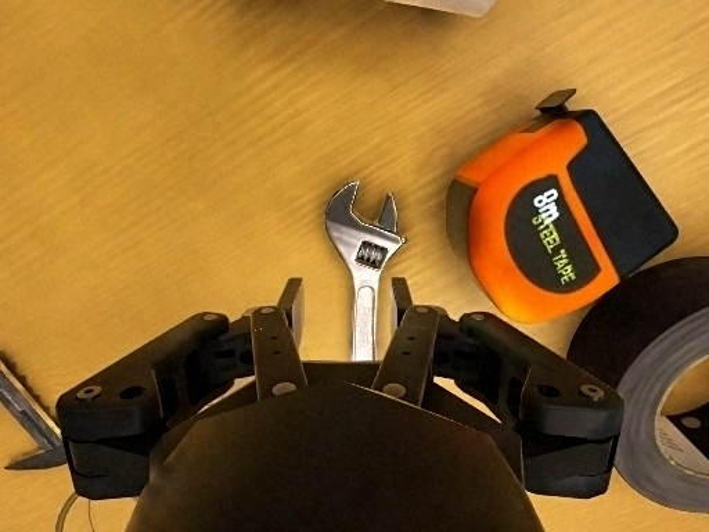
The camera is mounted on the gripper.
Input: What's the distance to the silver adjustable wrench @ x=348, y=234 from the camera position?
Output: 0.228 meters
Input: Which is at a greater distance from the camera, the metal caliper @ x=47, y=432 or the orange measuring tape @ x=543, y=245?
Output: the metal caliper
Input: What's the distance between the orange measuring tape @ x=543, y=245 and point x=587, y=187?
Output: 0.029 meters
